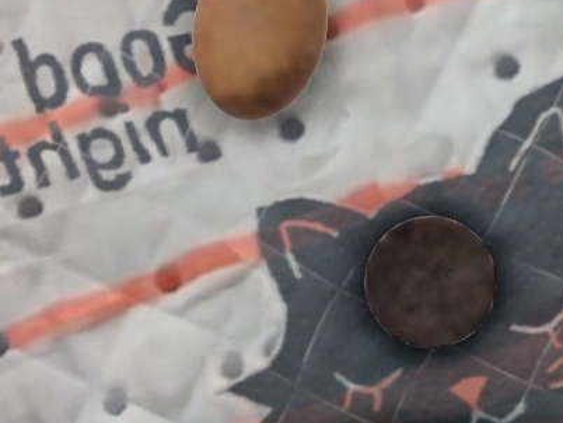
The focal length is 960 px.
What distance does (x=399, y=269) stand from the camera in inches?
12.78

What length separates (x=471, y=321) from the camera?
32.1 cm

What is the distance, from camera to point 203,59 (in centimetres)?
31.1

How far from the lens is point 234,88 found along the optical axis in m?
0.308

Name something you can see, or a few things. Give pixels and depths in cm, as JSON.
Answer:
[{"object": "brown egg", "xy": [254, 66], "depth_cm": 30.4}, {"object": "dark brown round cookie", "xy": [406, 273], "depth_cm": 32.5}]

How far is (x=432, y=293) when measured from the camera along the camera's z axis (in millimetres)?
323

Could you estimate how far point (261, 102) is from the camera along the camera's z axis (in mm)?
311

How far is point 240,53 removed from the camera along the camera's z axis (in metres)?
0.303

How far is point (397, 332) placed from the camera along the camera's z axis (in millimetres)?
323
